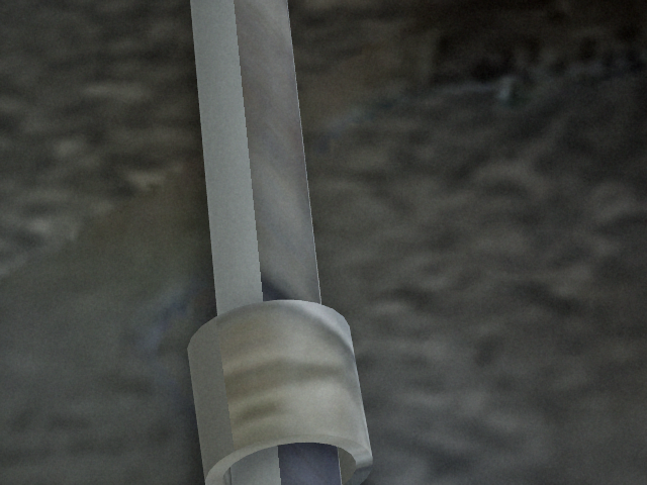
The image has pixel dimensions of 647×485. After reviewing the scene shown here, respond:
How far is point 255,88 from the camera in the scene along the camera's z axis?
0.589 metres

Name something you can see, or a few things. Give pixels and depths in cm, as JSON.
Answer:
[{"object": "pvc fitting", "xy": [259, 381], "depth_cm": 53.6}]

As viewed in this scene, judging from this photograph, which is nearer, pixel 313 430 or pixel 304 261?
pixel 313 430

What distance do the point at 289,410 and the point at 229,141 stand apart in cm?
8.4

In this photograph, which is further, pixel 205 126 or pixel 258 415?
pixel 205 126

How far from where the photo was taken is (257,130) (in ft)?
1.911

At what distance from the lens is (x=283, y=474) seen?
534 millimetres

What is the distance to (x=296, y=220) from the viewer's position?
57.2cm

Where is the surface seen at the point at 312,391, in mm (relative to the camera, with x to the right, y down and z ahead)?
(-2, 34, 535)

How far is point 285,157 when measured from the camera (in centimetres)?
58.1

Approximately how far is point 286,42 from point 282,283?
0.249 ft

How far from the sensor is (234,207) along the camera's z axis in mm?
573

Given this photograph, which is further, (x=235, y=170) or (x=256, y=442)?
(x=235, y=170)

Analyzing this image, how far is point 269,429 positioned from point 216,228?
67 mm

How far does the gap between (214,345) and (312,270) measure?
0.037 metres

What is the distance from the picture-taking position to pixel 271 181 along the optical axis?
57.5 centimetres

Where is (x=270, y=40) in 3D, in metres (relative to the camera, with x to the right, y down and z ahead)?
(-0.014, -0.052, 0.599)

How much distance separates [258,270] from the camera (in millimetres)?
562
